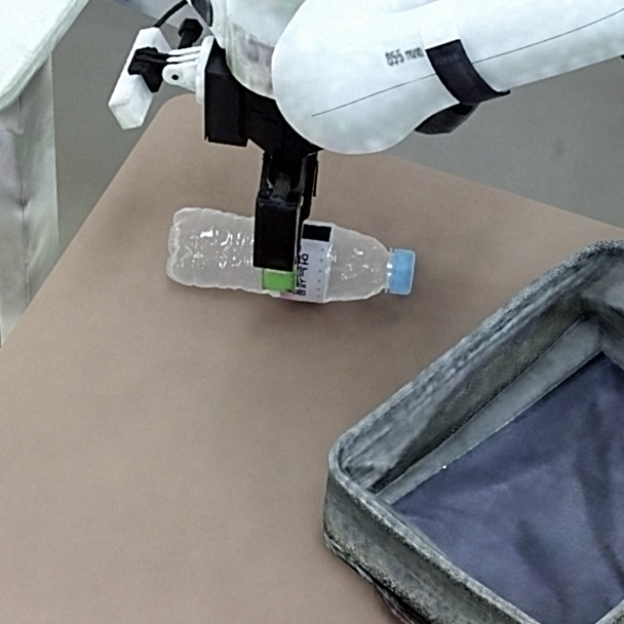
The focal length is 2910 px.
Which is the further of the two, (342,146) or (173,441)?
(173,441)

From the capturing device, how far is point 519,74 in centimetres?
162.4

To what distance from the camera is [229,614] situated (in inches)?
72.16

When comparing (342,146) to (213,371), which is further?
(213,371)

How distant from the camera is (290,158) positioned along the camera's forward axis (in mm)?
1877

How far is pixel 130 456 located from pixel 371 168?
0.317 metres

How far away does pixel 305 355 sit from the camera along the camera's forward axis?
77.97 inches

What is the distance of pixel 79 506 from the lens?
1.886 m

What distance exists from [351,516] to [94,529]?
173 mm

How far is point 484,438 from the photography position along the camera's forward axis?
6.301 feet

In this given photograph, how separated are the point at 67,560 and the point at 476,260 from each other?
384mm

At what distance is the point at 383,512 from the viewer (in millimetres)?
1792

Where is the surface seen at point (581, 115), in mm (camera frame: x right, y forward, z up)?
(317, 3435, 232)

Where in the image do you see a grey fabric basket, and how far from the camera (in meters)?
(551, 577), 1.856 meters

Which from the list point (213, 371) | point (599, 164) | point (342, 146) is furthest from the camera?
point (599, 164)

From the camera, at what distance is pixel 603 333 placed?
1976mm

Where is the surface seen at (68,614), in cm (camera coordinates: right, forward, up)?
(-15.3, 182.8, -19.0)

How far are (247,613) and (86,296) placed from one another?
0.953 feet
